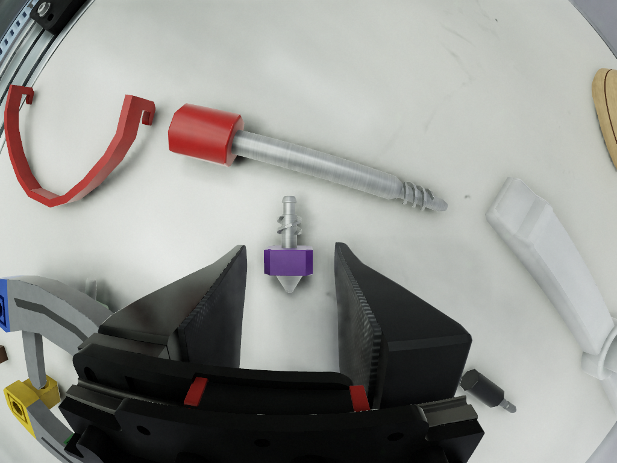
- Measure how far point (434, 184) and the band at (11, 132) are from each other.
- approximately 11.2 in
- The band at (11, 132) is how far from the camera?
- approximately 4.8 in
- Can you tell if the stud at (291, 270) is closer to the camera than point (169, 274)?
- yep
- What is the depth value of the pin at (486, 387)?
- approximately 5.2 in
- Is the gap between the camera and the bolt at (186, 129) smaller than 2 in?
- nope
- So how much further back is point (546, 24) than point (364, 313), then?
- approximately 2.7 in
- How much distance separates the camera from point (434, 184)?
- approximately 5.5 in
